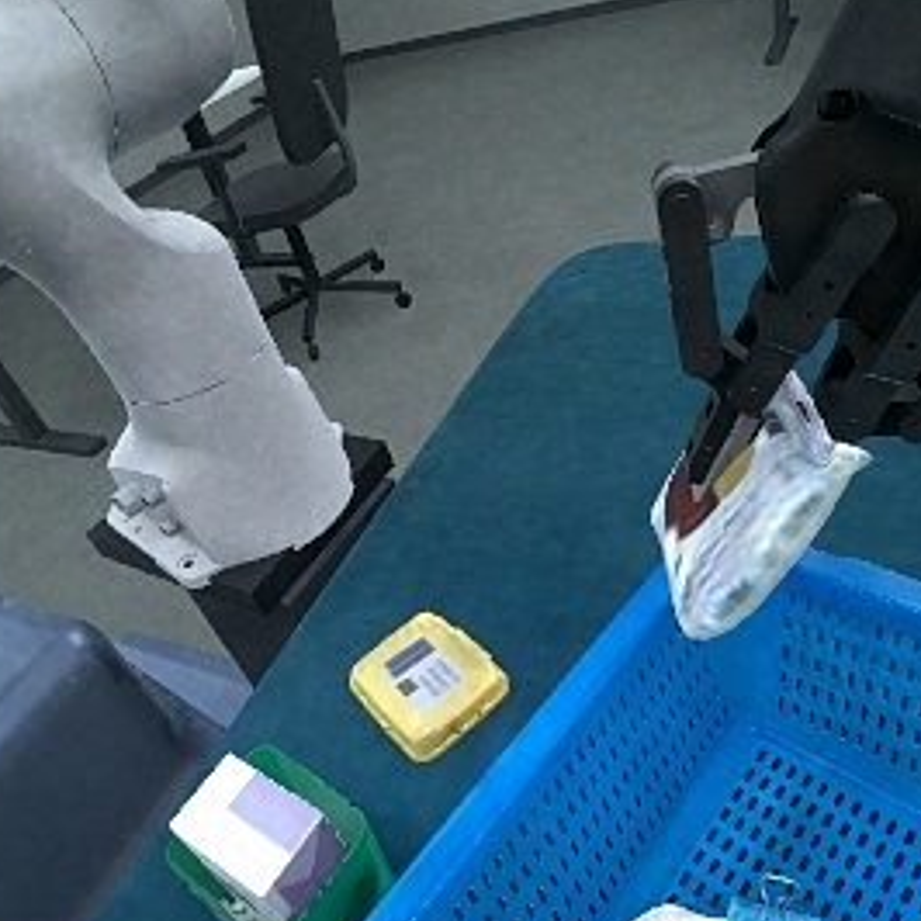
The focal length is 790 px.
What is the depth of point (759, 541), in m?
0.223
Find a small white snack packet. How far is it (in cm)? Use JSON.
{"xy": [708, 576], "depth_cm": 23.7}
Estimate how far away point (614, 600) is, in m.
0.491
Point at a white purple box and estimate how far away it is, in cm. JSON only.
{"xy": [247, 815], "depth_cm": 34.1}
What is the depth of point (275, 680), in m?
0.513
